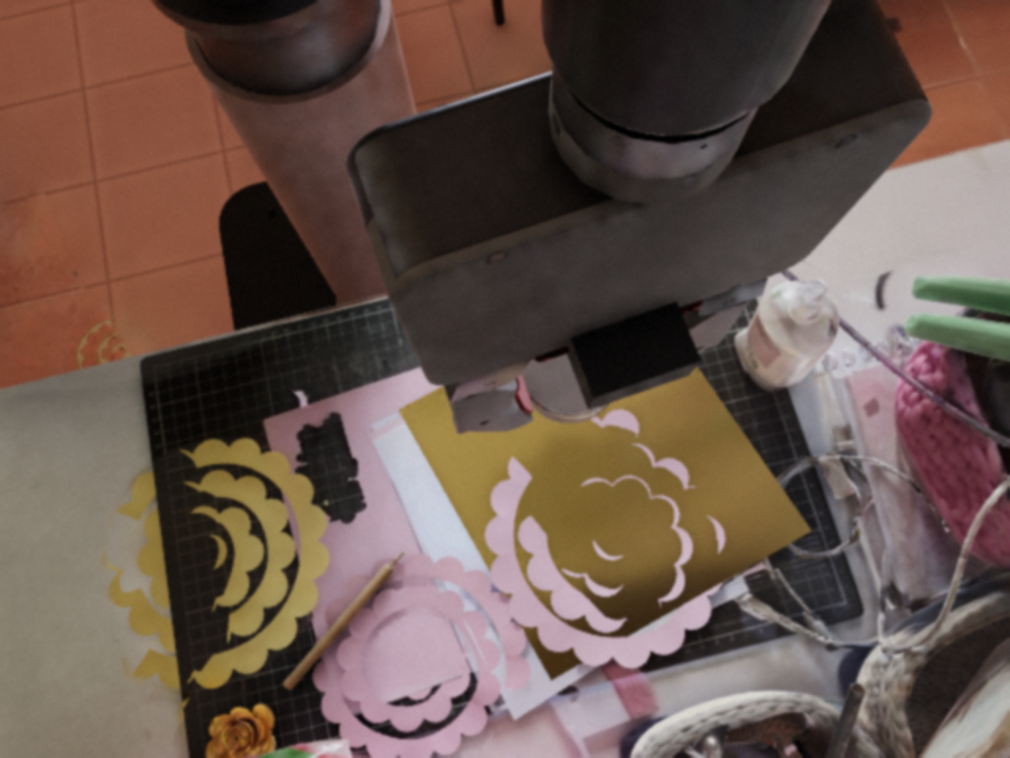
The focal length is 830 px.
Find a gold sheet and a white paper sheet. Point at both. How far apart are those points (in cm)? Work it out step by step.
Gold sheet: at (742, 485), depth ≈ 58.2 cm
White paper sheet: at (407, 458), depth ≈ 59.6 cm
Offset in the image plane ≈ 23.6 cm
Depth offset = 59.6 - 58.2 = 1.4 cm
Distance = √(offset in the image plane² + depth offset²) = √(23.6² + 1.4²) = 23.6 cm
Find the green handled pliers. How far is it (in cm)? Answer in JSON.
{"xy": [961, 337], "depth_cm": 47.5}
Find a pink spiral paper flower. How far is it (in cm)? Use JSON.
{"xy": [521, 599], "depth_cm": 56.2}
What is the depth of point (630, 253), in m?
0.227
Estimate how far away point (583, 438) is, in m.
0.595
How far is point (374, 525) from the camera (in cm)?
58.4
